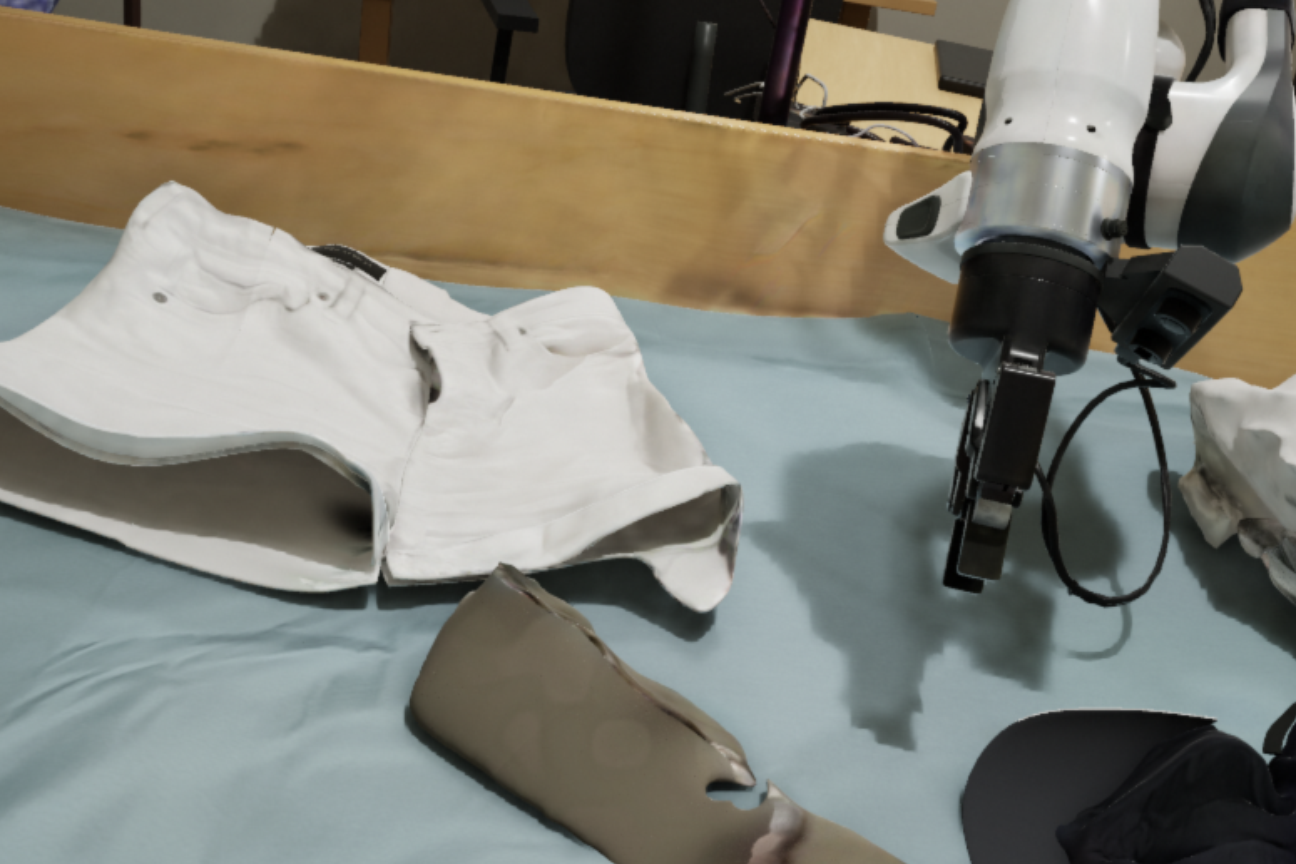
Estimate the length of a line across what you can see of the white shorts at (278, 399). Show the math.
Actual size ~ 46.9 cm
Edges: (22, 335), (742, 516)
Size in the image = sqrt((742 - 22)**2 + (516 - 335)**2) = 742 px
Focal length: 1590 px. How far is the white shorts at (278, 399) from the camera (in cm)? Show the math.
Depth = focal length * actual size / size in the image = 1590 * 46.9 / 742 = 100.5 cm
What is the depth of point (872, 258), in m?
1.306
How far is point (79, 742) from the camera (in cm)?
73.8
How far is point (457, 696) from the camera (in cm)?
80.7
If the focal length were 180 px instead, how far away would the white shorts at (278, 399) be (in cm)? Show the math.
Depth = focal length * actual size / size in the image = 180 * 46.9 / 742 = 11.4 cm
